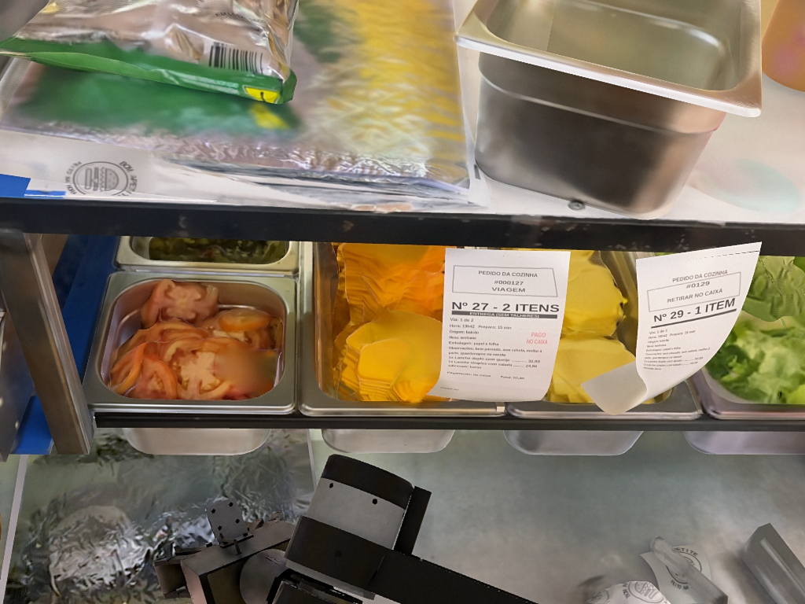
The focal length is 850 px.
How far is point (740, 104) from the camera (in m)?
0.466
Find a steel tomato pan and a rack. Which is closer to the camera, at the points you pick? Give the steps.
Steel tomato pan: pixel (240, 292), depth ≈ 85.0 cm
Rack: pixel (740, 211), depth ≈ 57.5 cm
Depths: 57.5 < 85.0
Closer: rack
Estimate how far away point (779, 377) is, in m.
0.832
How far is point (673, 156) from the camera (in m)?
0.511
